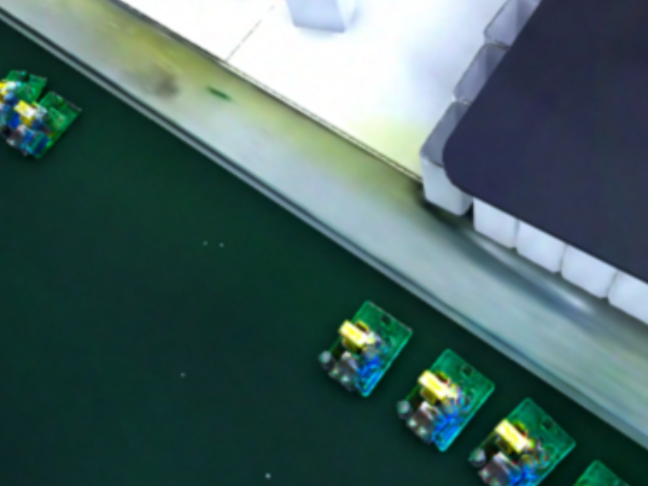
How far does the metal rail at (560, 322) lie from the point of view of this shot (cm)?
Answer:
36.7 cm
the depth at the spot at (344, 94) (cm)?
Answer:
44.2 cm
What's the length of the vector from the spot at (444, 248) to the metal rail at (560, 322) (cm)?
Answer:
6.9 cm
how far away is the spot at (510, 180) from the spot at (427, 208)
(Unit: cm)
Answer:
7.2 cm
